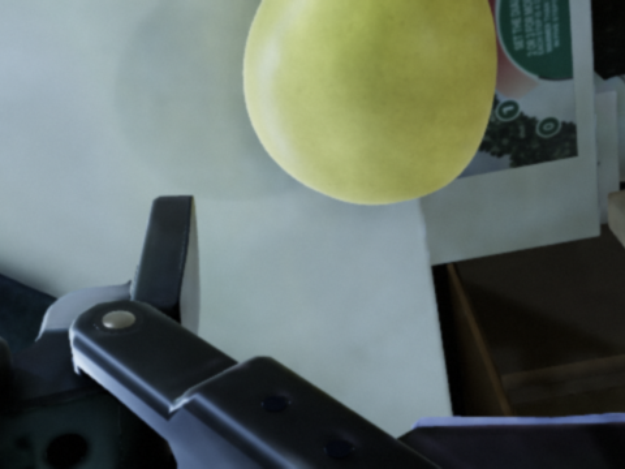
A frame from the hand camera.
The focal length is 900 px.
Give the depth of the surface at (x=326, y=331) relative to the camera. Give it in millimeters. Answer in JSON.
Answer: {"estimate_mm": 321}
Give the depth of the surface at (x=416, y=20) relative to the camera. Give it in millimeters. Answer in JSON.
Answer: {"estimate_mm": 211}
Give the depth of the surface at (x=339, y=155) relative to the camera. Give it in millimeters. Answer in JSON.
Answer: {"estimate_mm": 228}
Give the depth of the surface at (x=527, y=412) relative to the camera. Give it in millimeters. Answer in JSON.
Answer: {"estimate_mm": 815}
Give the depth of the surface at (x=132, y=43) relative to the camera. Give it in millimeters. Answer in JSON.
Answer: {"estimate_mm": 271}
